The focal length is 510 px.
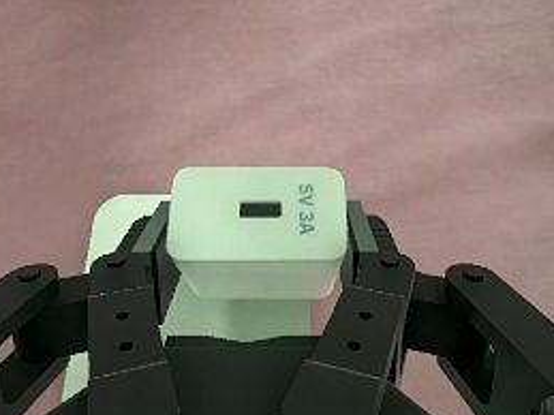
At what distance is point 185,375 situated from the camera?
94 mm

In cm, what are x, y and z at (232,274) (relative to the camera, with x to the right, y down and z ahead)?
(-1.3, 1.9, 15.5)

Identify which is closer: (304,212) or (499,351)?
(499,351)

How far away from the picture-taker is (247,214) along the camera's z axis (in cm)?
14.8

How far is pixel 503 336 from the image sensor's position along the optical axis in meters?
0.101

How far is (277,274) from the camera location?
0.509 ft

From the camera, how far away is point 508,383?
0.102 m

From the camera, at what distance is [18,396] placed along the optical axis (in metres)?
0.116

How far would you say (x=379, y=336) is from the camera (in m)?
0.093

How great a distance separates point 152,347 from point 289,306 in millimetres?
117

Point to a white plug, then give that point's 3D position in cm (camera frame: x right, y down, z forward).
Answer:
(251, 229), at (-0.7, 0.5, 14.5)

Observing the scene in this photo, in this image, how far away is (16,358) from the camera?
0.416 ft

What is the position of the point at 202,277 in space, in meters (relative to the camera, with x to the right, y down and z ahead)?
(-0.022, 0.020, 0.158)

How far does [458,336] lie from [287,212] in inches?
2.12

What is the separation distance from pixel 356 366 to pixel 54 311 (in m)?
0.072

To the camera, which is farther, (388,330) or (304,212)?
(304,212)

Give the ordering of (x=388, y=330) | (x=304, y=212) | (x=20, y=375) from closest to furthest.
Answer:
(x=388, y=330) → (x=20, y=375) → (x=304, y=212)

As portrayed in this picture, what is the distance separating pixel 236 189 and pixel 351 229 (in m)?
0.035
